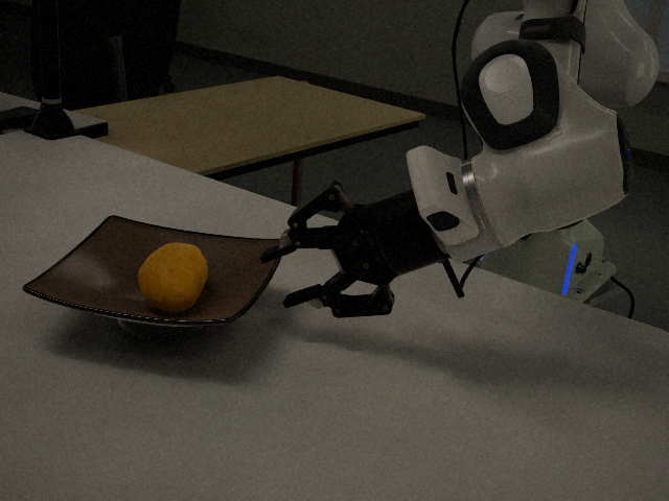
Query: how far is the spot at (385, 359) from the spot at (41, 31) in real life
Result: around 34.8 inches
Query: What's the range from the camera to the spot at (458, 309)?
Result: around 41.0 inches
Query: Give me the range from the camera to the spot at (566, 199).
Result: around 31.6 inches
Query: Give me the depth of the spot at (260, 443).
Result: around 30.7 inches
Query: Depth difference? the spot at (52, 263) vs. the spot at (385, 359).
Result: around 6.0 inches
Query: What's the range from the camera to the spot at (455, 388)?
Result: around 34.8 inches
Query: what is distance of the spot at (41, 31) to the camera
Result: around 58.3 inches
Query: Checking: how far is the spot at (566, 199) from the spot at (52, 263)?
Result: around 23.4 inches
